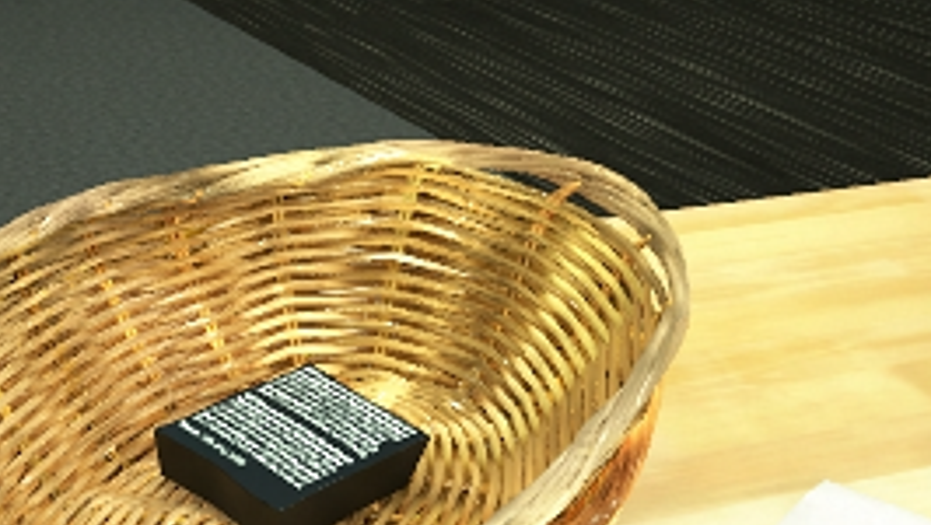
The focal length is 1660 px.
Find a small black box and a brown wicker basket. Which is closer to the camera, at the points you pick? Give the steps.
Small black box: at (288, 439), depth: about 38.2 cm
Brown wicker basket: at (411, 302), depth: about 44.1 cm
Depths: 38.2 < 44.1
Closer to the camera: small black box
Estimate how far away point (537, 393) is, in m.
0.405
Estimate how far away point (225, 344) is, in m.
0.434
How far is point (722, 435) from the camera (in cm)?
48.3
